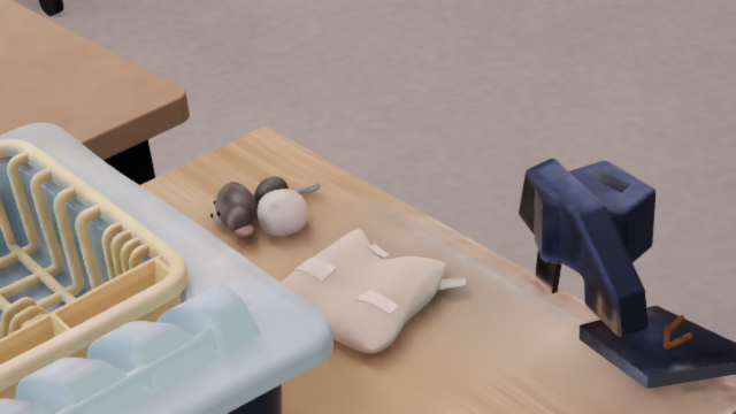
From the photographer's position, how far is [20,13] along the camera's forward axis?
1128mm

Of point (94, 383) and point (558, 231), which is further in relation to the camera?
point (558, 231)

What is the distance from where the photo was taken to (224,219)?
0.746m

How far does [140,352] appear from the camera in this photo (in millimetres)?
504

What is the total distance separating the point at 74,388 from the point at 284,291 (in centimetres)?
11.0

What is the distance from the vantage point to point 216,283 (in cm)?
56.8

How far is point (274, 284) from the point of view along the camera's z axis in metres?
0.565

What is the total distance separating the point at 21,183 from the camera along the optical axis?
2.194 feet

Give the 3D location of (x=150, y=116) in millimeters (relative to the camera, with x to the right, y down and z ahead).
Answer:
(-164, -68, 954)

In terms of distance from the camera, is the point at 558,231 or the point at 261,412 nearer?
the point at 261,412

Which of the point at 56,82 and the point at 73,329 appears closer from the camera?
the point at 73,329

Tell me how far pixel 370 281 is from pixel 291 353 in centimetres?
15.4

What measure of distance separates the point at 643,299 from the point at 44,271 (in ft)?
1.011

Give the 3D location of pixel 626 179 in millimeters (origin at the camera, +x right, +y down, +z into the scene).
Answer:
(131, -14, 640)

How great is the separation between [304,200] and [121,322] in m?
0.221

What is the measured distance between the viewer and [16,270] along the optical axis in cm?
68.5

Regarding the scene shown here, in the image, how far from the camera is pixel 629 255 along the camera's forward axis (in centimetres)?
63.4
